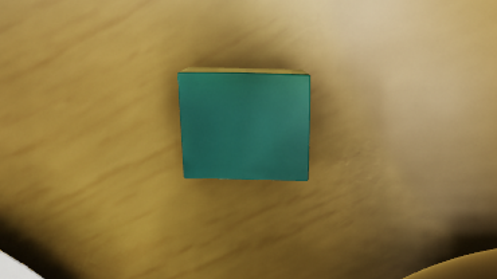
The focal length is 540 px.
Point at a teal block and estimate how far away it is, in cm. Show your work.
Pixel: (273, 122)
Opposite edges: (179, 124), (310, 124)
Size in pixels = 310 - 179 = 131 px
Physical size: about 3.2 cm
Distance = focal length * physical size / size in pixels = 540 * 3.2 / 131 = 13.2 cm
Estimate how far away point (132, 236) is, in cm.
16.6
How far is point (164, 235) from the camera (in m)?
0.166
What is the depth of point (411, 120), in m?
0.156
